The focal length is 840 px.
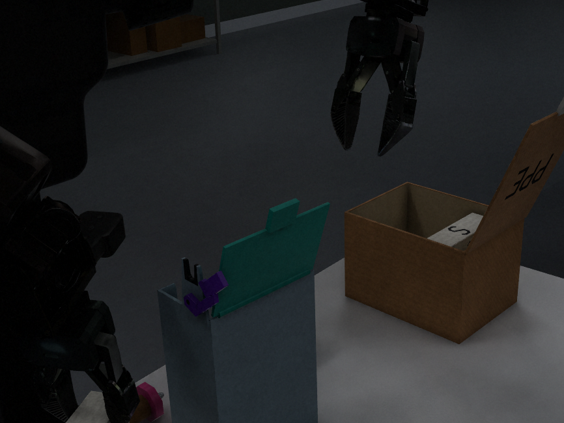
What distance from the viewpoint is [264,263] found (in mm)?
858

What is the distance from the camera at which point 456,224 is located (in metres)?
1.282

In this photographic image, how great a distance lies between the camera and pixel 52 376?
2.852 ft

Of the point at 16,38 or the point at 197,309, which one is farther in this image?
the point at 16,38

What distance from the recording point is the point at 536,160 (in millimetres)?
1125

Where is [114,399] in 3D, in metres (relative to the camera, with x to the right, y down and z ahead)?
(-0.175, 0.196, 0.868)

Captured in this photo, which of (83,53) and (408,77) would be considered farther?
(83,53)

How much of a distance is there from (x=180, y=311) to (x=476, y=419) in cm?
43.1

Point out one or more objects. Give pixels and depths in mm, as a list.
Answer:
- end disc (146,388): 1073 mm
- dispenser box (266,403): 946 mm
- supply box (446,283): 1206 mm

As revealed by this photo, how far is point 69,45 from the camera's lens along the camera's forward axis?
1198mm

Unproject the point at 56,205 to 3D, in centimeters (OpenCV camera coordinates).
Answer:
(-21.3, -0.5, 79.2)

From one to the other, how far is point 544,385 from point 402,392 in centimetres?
19.3

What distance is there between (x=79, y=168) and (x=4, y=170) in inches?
23.95

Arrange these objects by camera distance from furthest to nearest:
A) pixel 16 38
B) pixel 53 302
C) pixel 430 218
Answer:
pixel 430 218 > pixel 16 38 > pixel 53 302

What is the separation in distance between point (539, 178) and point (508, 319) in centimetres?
23.4

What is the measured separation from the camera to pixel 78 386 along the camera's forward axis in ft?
8.183

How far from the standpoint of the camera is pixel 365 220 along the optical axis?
128.2 cm

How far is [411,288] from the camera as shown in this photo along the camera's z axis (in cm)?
125.8
